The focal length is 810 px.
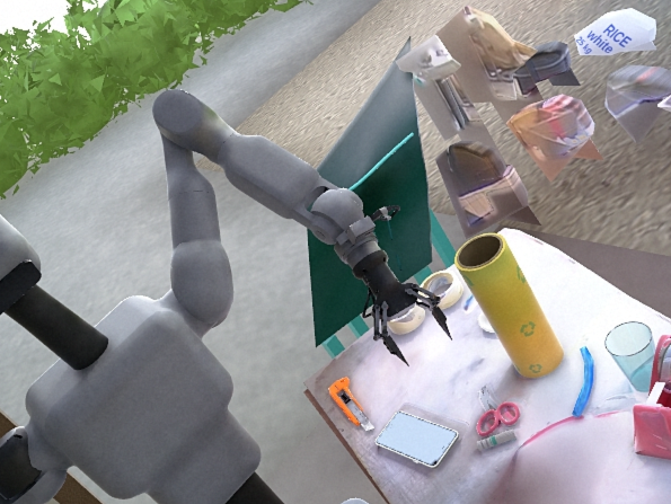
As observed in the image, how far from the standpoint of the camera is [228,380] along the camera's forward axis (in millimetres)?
1425

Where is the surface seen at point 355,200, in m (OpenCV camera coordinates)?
(0.036, -0.093, 1.444)

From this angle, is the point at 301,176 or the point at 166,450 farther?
the point at 301,176

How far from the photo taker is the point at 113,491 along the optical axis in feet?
4.390

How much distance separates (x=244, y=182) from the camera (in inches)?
57.68

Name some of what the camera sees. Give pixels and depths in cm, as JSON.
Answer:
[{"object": "tape roll", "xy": [432, 281], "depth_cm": 175.4}, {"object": "blue curved strip", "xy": [583, 400], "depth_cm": 131.7}, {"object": "yellow tube", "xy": [524, 336], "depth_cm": 136.4}, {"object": "phone", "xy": [415, 443], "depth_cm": 143.1}, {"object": "pink scissors", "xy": [485, 398], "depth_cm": 143.6}, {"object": "orange utility knife", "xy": [344, 400], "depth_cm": 161.9}]

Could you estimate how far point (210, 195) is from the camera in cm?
148.2

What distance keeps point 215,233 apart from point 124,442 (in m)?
0.396

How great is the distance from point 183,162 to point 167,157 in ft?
0.125

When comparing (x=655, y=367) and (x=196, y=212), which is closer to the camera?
(x=655, y=367)

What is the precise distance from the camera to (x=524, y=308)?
4.397ft

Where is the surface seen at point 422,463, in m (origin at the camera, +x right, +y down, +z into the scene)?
(0.150, 0.366, 1.389)

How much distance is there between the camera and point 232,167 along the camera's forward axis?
4.801ft

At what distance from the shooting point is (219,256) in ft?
4.670

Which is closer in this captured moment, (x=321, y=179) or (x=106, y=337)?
(x=106, y=337)

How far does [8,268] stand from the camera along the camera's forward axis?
3.753 ft

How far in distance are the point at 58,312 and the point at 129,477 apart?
301 millimetres

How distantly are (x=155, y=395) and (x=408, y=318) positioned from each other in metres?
0.578
